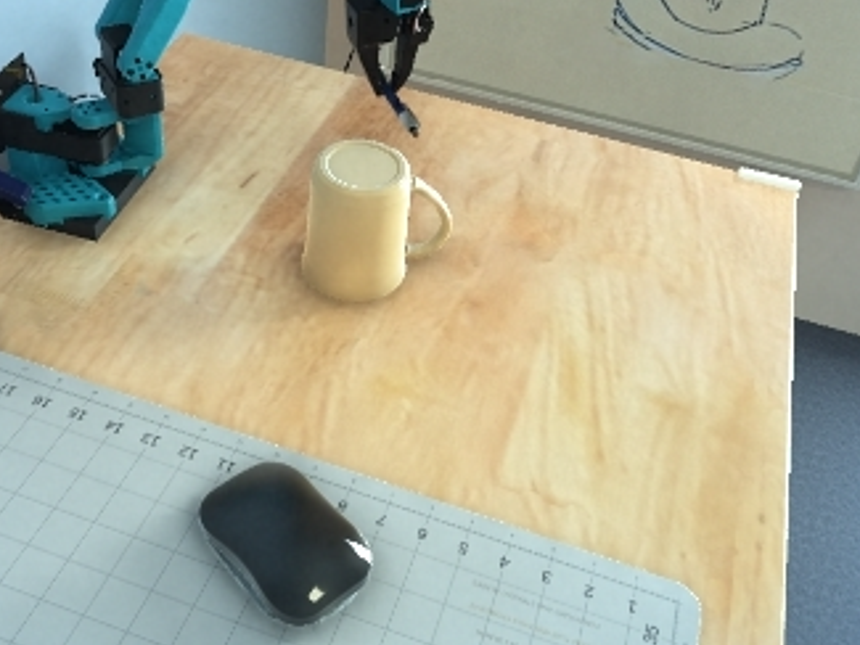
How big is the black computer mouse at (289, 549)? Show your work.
True size ≈ 10.1 cm
Edge pixels: (225, 482), (343, 606)
Size in the image = √((343 - 225)² + (606 - 482)²) = 171 px
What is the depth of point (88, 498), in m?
0.569
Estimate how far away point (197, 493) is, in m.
0.580
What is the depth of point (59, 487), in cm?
57.1
